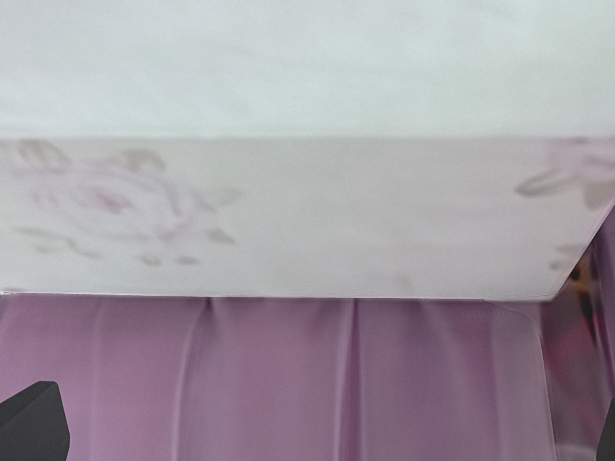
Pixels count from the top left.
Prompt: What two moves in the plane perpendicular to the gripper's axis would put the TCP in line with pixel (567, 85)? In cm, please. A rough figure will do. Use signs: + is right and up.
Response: [+16, -6]

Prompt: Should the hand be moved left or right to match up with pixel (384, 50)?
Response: right

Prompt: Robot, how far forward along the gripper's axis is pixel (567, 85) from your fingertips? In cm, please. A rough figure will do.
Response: 39

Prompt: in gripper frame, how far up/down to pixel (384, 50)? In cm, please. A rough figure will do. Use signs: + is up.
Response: -4

